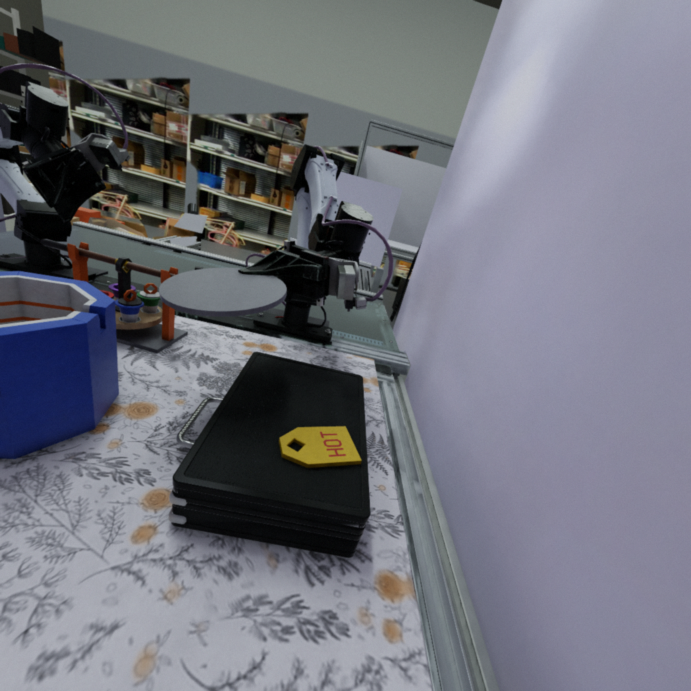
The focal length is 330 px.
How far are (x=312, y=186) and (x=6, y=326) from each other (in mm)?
562

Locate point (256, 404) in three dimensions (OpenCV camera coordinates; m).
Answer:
(-0.121, 0.080, 0.447)

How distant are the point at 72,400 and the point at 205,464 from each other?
0.19 metres

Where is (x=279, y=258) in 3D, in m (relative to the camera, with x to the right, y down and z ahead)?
(-0.109, -0.143, 0.537)

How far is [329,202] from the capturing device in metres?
0.65

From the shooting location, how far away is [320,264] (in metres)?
0.49

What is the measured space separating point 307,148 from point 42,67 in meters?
0.48

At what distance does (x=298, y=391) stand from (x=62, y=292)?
0.34m

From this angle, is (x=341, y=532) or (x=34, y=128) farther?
(x=34, y=128)

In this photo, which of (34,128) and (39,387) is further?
(34,128)

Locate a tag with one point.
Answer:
(316,453)

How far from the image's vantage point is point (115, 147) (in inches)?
25.49

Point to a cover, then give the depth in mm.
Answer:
[227, 284], 448 mm

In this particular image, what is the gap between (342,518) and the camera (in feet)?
1.08

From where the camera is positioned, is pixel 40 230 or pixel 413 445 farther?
pixel 40 230

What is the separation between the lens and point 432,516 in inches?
19.16

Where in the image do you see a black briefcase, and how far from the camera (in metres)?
(245, 450), 0.370 metres

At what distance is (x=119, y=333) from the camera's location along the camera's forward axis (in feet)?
2.06

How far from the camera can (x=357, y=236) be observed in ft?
1.78

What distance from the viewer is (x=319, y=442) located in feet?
1.32
